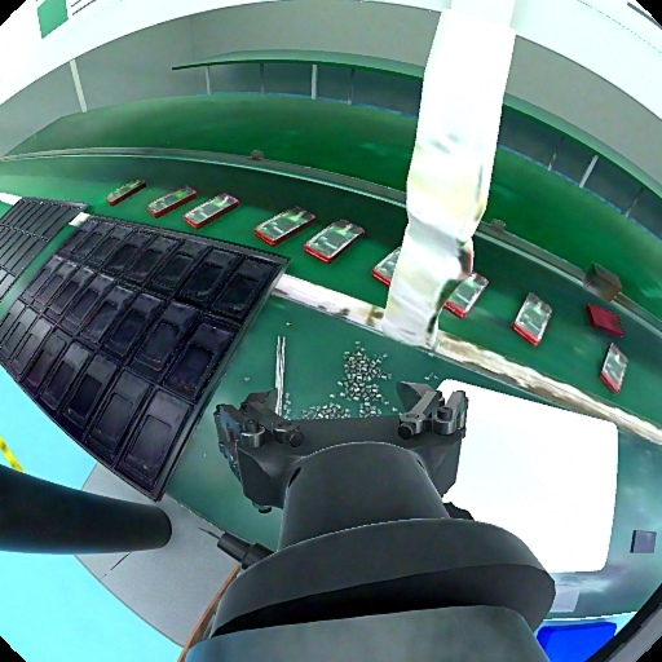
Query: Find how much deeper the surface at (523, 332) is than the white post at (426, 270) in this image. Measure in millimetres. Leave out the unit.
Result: 150
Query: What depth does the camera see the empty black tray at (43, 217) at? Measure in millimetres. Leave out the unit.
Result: 605
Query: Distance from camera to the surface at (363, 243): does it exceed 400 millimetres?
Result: yes
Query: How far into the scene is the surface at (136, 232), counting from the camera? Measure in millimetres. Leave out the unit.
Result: 545
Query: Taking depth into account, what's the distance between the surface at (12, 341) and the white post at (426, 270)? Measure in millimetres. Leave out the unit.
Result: 744
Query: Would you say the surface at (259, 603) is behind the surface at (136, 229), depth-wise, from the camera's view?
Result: no
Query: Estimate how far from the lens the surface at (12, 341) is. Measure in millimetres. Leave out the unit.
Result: 382
